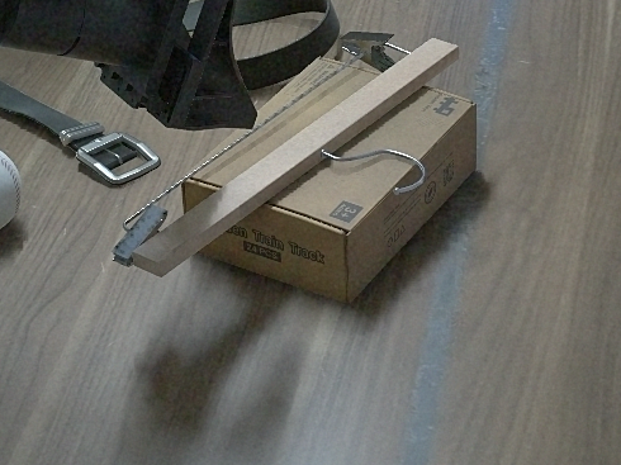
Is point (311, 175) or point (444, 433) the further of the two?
point (311, 175)

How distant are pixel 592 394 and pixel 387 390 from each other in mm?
139

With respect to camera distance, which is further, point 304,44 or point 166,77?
point 304,44

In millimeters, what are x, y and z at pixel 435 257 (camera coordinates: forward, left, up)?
(1362, -93, -19)

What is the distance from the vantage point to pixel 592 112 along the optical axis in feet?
4.978

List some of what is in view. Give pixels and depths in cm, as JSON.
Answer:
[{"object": "wooden hanger", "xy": [393, 84], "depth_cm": 141.1}]

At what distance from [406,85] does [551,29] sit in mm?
272

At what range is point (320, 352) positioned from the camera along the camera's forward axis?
127.8cm

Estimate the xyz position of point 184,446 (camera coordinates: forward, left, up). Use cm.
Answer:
(120.5, 8.3, -14.2)

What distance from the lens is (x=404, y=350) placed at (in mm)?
1276

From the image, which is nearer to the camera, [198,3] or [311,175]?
[311,175]

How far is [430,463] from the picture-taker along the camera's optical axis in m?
1.182

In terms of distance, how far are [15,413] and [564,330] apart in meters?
0.386

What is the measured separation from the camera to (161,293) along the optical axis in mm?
1342

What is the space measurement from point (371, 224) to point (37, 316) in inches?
9.93

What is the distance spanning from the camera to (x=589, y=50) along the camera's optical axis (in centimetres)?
160.0

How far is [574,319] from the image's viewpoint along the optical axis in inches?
50.98

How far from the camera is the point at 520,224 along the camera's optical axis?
1392 millimetres
